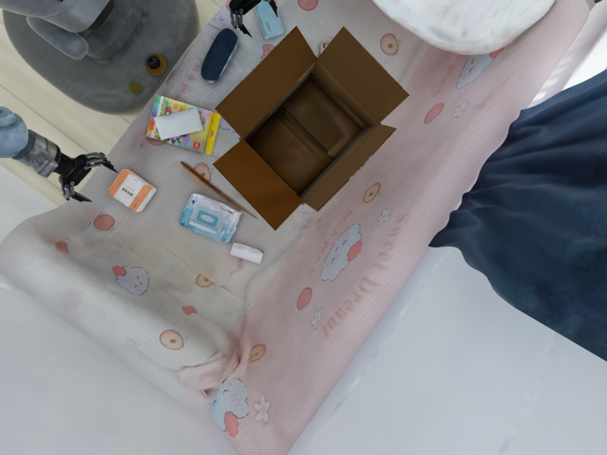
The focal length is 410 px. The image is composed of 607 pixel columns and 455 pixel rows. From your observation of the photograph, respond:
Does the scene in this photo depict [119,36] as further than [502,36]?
Yes

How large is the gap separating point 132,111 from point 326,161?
0.715 metres

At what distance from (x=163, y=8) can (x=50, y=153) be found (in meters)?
0.678

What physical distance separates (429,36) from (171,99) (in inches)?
28.94

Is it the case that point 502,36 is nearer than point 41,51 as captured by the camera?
Yes

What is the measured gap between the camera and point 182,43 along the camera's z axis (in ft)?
4.482

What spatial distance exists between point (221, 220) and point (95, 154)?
388mm

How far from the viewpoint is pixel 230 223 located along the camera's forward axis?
1266mm

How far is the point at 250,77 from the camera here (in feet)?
3.232

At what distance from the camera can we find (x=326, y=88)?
4.026 ft

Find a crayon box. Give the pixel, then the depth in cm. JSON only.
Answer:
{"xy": [210, 117], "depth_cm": 124.0}

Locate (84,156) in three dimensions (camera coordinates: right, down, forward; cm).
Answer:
(-54.7, -17.8, 103.0)

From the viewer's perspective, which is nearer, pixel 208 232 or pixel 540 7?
pixel 540 7

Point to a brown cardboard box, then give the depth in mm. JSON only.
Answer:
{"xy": [292, 137], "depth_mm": 1266}

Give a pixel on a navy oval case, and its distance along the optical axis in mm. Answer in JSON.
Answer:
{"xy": [219, 60], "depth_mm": 1204}

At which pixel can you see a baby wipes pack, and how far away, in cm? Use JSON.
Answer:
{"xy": [224, 217], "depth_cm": 126.5}

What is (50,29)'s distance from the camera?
39.11 inches

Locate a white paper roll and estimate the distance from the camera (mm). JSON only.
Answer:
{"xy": [235, 249], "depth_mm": 1283}

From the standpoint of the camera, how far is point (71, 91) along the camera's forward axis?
1.355 metres

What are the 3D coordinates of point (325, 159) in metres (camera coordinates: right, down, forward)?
(0.067, -0.211, 1.281)

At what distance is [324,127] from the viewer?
126.8cm

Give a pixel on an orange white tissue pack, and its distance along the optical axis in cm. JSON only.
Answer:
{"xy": [125, 185], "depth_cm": 122.5}

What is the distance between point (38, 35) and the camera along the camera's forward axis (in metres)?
1.305
